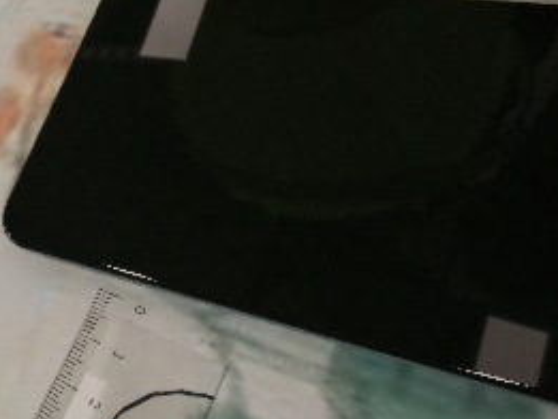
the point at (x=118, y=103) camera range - 10 cm
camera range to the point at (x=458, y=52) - 9 cm
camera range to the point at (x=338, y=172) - 9 cm
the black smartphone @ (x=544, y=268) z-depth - 8 cm
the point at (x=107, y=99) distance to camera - 10 cm
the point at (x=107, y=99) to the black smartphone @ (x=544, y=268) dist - 9 cm
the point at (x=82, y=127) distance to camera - 10 cm
